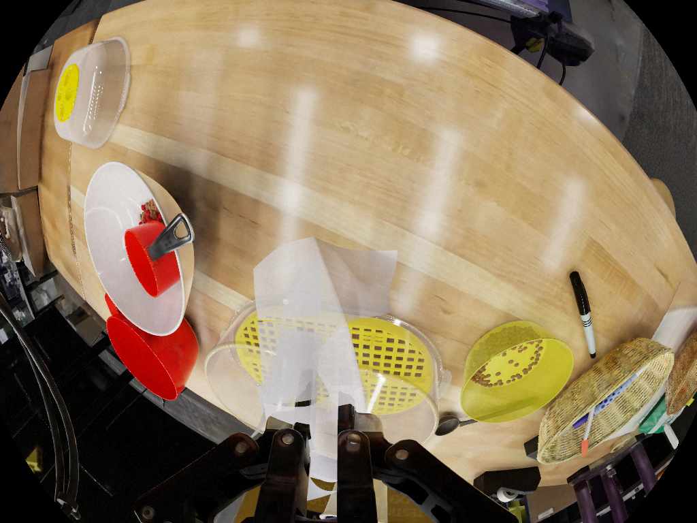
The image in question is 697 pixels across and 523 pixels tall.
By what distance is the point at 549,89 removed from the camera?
133mm

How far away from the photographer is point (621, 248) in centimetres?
16.2

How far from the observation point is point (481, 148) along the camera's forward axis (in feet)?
0.548

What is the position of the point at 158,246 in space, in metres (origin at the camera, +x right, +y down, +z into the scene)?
(-0.145, -0.012, 0.163)

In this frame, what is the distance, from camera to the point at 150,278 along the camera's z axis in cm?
22.6

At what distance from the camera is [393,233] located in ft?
0.676

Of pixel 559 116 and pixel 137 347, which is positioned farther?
pixel 137 347

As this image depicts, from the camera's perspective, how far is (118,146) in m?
0.220

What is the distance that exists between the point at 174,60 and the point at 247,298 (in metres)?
0.274

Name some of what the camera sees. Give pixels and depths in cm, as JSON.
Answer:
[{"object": "black tape dispenser", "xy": [497, 483], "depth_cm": 30.6}, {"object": "red measuring cup", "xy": [143, 241], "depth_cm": 17.8}, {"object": "wicker basket", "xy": [570, 406], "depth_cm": 19.9}, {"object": "yellow bowl", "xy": [533, 392], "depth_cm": 21.3}, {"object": "clear lid", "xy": [103, 97], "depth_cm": 16.7}, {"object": "translucent white sheet", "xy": [316, 293], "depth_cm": 10.4}]

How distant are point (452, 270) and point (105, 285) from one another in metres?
0.371

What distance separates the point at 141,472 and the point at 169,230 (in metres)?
1.301

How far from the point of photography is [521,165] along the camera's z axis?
16.4 centimetres

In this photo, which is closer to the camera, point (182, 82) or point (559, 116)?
point (559, 116)

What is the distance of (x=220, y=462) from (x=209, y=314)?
0.250 meters

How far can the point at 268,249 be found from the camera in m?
0.233

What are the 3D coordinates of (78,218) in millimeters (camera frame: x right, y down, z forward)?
(-488, -78, 287)
